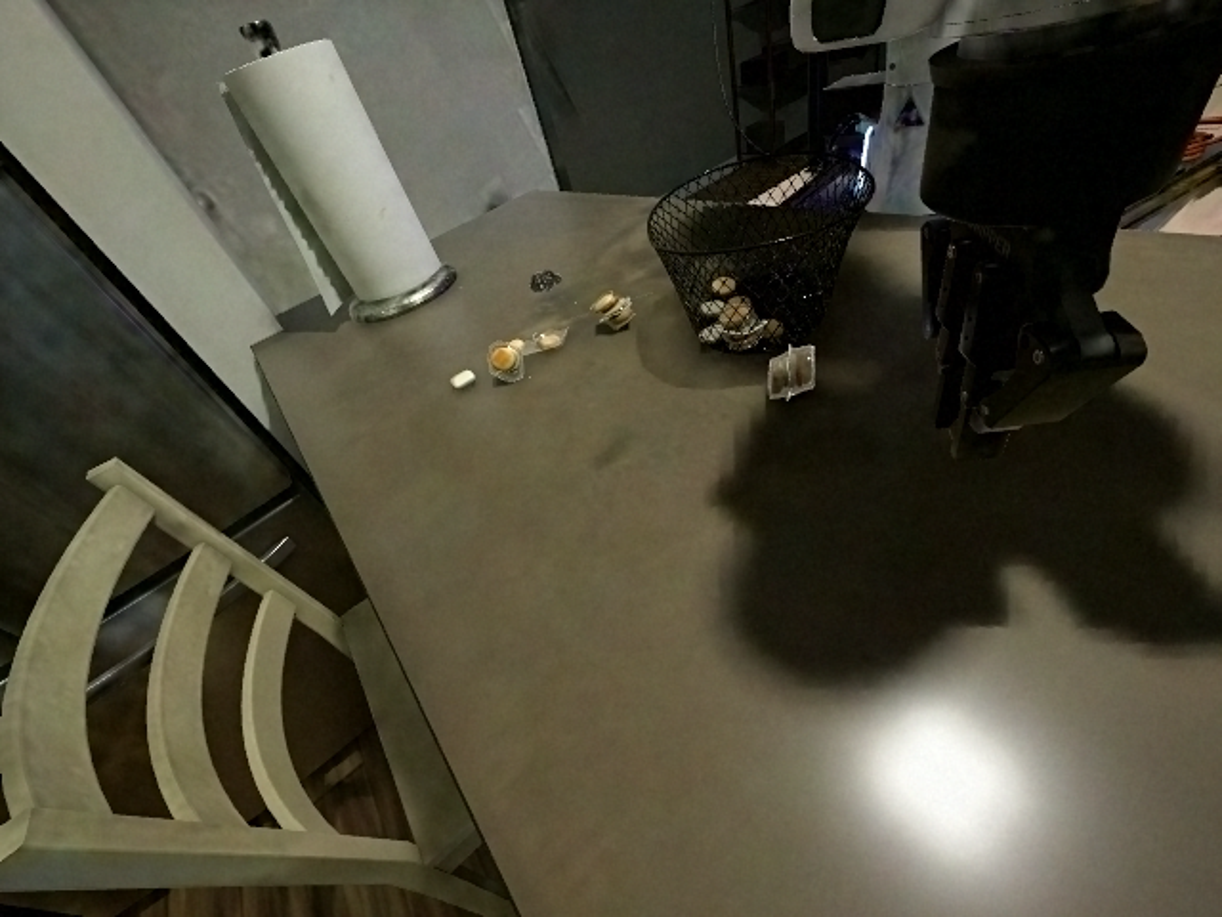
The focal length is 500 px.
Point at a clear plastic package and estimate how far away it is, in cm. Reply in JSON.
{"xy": [785, 371], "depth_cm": 35.6}
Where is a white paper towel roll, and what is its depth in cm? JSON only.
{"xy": [293, 117], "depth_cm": 58.8}
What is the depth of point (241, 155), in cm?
121.9
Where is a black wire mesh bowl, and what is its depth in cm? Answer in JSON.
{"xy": [768, 276], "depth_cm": 51.8}
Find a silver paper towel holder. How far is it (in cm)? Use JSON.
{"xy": [401, 306], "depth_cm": 72.5}
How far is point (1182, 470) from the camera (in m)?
0.257
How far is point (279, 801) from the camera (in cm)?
44.0
